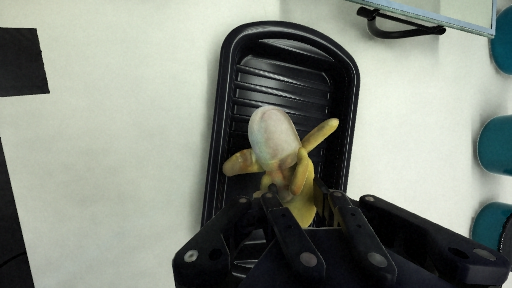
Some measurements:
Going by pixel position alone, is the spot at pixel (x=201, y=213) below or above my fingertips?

Below.

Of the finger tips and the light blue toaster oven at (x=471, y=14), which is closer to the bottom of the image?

The finger tips.

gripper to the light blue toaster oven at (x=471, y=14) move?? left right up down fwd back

Right by 8.5 inches, then up by 7.0 inches, then forward by 2.9 inches.

